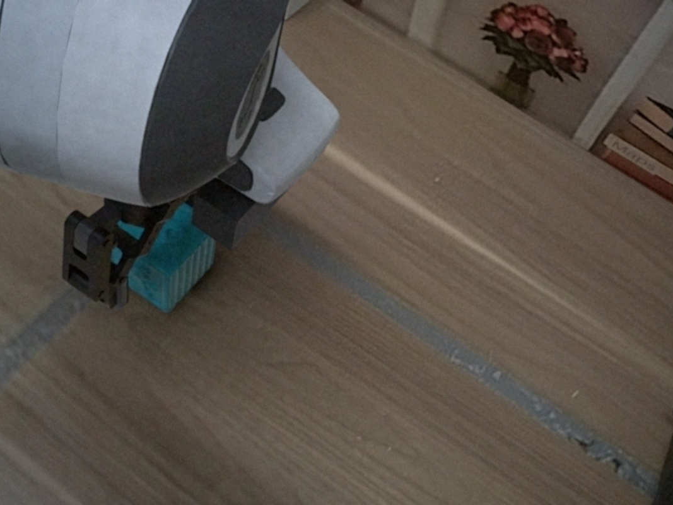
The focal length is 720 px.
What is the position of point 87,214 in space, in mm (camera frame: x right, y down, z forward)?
(-190, -29, 547)

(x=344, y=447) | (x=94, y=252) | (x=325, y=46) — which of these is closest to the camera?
(x=94, y=252)

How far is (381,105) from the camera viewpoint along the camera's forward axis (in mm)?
676

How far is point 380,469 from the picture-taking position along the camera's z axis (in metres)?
0.491

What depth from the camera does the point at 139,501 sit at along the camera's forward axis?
17.60 inches

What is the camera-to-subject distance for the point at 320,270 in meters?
0.565

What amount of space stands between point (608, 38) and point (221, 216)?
0.411 m

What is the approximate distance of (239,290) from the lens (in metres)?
0.541

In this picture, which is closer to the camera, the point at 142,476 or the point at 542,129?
the point at 142,476

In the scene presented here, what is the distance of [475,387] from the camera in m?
0.540

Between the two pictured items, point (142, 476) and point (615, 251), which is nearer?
point (142, 476)

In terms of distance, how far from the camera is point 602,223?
655 mm

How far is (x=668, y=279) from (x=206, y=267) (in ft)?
1.309

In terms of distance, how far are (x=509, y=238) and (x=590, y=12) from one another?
0.636ft

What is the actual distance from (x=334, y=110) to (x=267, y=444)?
238mm

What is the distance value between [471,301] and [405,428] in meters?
0.125

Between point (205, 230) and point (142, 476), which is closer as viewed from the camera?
point (205, 230)

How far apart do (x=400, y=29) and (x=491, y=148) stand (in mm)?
157

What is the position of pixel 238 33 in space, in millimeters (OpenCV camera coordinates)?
(-29, -66, 217)

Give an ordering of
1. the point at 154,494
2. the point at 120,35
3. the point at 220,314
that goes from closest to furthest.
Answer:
the point at 120,35, the point at 154,494, the point at 220,314

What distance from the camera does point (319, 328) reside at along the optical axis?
53.8 cm

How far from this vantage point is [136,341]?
50.2 cm

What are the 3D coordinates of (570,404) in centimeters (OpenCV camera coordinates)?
(17.7, 11.5, 54.9)
